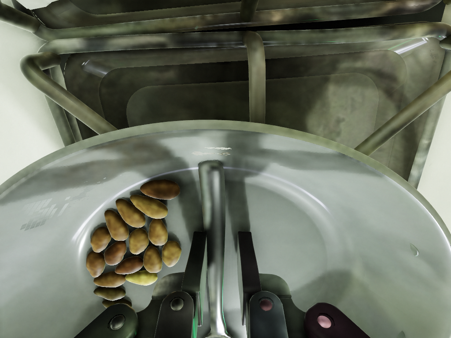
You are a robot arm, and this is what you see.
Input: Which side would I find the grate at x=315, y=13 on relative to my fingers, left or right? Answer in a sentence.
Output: The grate at x=315, y=13 is positioned to the gripper's right.
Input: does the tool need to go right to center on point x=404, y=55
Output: Yes
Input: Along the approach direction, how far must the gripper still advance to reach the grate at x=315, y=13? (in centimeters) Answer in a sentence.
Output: Ignoring sideways offset, the grate at x=315, y=13 is ahead of the fingertips along the approach axis by 4.0 cm.
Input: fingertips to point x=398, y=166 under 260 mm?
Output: Yes
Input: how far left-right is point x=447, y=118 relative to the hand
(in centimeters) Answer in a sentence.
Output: The TCP must translate sideways to align with point x=447, y=118, by 13.9 cm to the right.
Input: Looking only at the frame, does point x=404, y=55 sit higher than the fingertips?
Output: Yes.
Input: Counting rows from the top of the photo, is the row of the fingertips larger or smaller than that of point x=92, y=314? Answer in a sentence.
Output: The row number is smaller for the fingertips.
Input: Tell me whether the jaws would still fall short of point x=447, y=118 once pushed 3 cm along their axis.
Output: Yes
